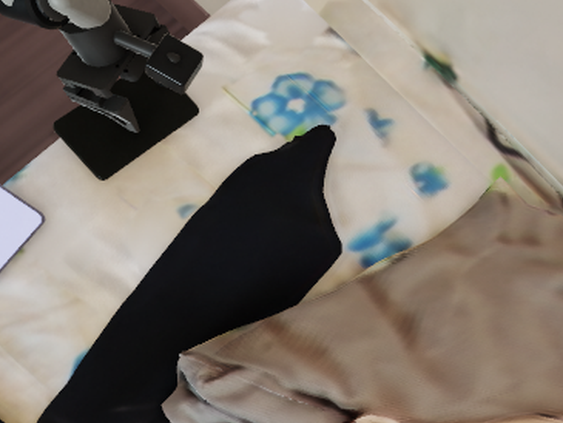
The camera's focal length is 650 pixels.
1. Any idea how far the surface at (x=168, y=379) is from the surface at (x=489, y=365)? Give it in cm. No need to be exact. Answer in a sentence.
The real-world distance between the surface at (x=168, y=379) and the surface at (x=489, y=365) is approximately 35 centimeters.
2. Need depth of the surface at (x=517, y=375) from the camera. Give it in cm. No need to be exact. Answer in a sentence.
As far as I can tell, the surface at (x=517, y=375) is 70 centimeters from the camera.
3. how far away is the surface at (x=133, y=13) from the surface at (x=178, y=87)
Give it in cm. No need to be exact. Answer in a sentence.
The distance separating the surface at (x=178, y=87) and the surface at (x=133, y=13) is roughly 12 centimeters.
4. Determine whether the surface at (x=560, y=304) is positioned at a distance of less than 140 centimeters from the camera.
yes
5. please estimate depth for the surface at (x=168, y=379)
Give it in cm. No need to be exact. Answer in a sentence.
The surface at (x=168, y=379) has a depth from the camera of 71 centimeters.
